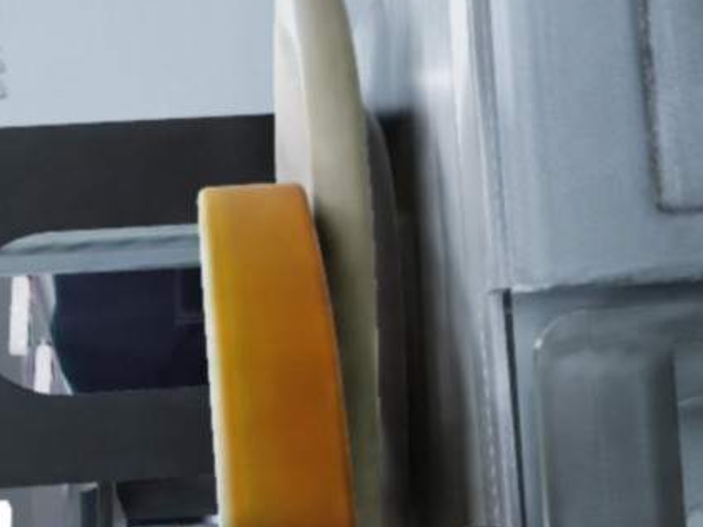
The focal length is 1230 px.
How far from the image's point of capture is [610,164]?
185mm

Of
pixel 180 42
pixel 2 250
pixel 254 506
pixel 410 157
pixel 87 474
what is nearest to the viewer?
pixel 254 506

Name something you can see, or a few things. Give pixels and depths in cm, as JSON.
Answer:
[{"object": "toy bread slice", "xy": [280, 361], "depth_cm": 19.5}]

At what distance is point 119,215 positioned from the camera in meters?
0.35

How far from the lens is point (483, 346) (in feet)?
0.65

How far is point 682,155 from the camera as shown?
18.4 centimetres

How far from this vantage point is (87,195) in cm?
34.5

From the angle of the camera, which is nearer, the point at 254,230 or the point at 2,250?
the point at 254,230

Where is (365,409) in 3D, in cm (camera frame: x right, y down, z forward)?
(0.3, 2.7, 23.4)

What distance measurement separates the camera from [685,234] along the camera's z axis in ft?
0.60

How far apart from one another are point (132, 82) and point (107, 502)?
1.318ft

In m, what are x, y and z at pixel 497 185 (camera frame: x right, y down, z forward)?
(0.022, -0.012, 0.188)

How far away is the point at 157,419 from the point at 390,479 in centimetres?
13.4

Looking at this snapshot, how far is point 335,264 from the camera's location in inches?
9.08

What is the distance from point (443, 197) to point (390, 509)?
0.247 feet

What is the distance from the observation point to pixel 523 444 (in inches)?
7.62

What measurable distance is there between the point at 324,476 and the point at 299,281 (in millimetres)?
35

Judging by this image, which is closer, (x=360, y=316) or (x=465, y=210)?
(x=465, y=210)
